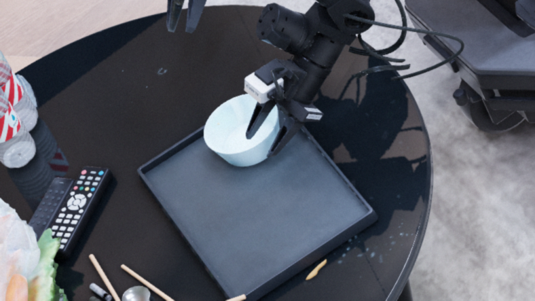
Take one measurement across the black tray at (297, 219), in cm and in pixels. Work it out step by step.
True size ≈ 24.4 cm
Edges: (188, 245), (321, 147)
Apparent size = √((321 − 188)² + (245 − 147)²) = 165 px
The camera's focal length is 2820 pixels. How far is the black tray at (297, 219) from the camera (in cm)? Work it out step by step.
Depth = focal length × true size ÷ apparent size = 2820 × 24.4 ÷ 165 = 417.0 cm
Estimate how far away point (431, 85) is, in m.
4.751
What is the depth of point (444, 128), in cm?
467.0
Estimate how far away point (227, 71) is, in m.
4.317
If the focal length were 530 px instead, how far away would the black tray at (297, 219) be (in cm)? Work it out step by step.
Depth = focal length × true size ÷ apparent size = 530 × 24.4 ÷ 165 = 78.4 cm
